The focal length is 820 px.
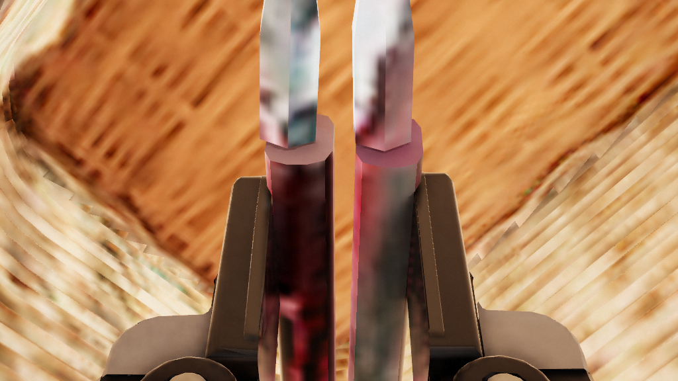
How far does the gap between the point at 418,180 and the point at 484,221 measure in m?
0.128

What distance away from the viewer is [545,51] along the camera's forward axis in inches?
8.60

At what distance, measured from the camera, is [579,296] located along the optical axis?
0.195 metres

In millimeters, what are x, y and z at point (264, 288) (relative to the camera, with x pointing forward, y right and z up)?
(104, -9, -12)

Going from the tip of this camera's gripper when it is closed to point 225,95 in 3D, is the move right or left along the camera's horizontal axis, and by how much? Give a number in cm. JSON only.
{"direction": "left", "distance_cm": 3.2}

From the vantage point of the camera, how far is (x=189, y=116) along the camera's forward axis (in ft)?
0.741

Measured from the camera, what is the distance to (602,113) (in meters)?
0.227

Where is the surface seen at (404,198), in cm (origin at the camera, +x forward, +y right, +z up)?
(11.8, 0.9, -0.1)

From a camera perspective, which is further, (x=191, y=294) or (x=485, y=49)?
(x=191, y=294)

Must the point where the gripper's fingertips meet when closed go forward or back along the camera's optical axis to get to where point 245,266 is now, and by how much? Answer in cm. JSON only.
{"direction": "back", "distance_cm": 2.3}

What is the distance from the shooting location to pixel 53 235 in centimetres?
21.6

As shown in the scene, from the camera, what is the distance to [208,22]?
21.4 centimetres

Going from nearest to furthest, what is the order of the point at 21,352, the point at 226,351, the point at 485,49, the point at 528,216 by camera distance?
the point at 226,351
the point at 21,352
the point at 485,49
the point at 528,216

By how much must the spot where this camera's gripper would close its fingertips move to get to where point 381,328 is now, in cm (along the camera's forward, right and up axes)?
(0.4, 0.6, -1.8)

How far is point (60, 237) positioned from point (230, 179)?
0.049m

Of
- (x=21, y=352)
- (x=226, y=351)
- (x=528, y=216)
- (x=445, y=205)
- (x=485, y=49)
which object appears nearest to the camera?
(x=226, y=351)

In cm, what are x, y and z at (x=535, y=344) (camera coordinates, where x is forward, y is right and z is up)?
(9.8, 2.4, -1.9)

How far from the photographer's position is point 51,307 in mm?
194

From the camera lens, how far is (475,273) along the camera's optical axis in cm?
24.2

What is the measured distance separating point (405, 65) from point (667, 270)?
98 mm

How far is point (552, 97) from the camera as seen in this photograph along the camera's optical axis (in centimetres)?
22.5

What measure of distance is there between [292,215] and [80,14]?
122 millimetres

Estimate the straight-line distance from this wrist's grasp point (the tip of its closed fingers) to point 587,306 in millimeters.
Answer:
85

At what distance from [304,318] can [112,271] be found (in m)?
0.106

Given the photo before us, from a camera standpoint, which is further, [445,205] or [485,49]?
[485,49]

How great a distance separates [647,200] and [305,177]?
0.383 feet
